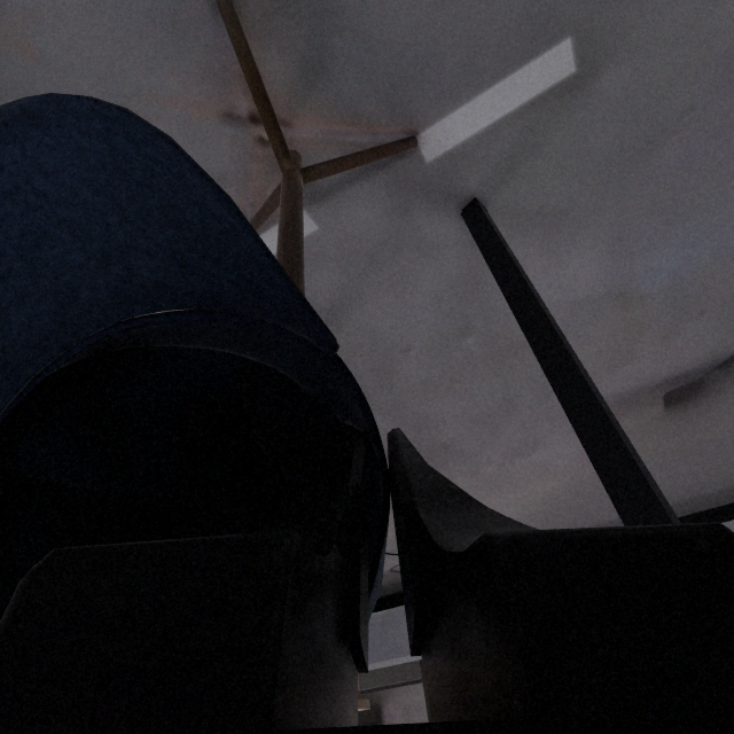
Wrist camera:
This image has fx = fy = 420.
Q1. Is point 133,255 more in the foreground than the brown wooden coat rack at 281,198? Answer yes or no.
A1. yes

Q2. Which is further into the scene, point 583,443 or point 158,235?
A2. point 583,443

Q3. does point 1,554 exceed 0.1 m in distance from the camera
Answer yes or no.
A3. yes

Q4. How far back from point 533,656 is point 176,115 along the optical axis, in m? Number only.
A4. 0.707

